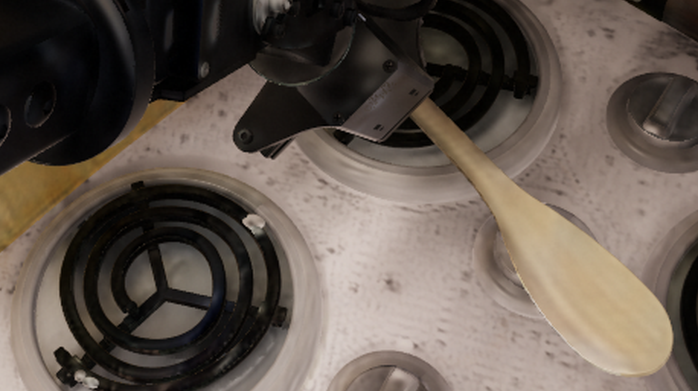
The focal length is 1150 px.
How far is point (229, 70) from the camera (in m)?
0.285
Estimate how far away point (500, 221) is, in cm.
40.2
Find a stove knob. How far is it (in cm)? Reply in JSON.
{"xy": [656, 114], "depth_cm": 51.5}
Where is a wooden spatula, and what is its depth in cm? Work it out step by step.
Pixel: (634, 344)
Edges: (432, 142), (659, 368)
Span in the image = √((659 − 432)² + (368 − 142)²) = 320 px
True span ≈ 10.9 cm
Distance from the camera = focal length × true span / span in the image = 1150 × 10.9 / 320 = 39.2 cm
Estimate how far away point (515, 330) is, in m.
0.481
